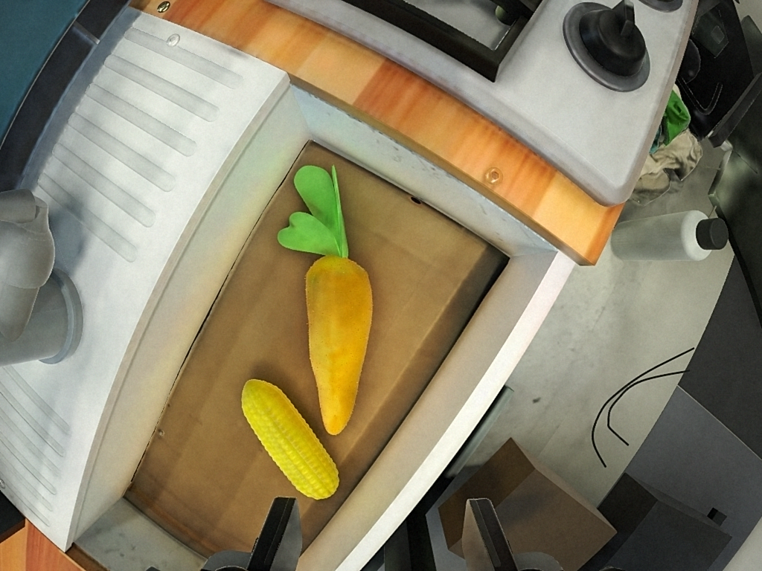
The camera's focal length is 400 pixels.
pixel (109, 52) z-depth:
15.0 centimetres
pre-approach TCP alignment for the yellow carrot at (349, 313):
left: 1.8 centimetres, up: 5.4 centimetres
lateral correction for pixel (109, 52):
left: 14.6 centimetres
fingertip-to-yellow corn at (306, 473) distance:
12.1 centimetres
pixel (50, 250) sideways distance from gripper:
left: 13.0 centimetres
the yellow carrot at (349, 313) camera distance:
21.3 centimetres
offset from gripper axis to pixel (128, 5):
left: 14.0 centimetres, up: 22.8 centimetres
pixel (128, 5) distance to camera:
14.8 centimetres
